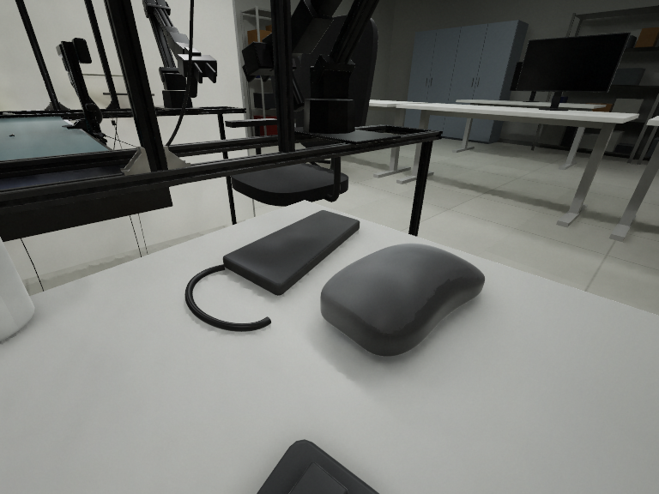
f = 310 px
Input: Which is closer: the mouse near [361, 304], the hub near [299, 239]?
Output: the mouse
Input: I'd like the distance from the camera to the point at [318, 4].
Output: about 594 millimeters
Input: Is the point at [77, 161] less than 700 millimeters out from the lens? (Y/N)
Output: Y
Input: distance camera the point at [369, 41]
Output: about 1225 millimeters
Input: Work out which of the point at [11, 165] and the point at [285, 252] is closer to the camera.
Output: the point at [285, 252]
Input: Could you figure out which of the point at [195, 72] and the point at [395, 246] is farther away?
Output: the point at [195, 72]
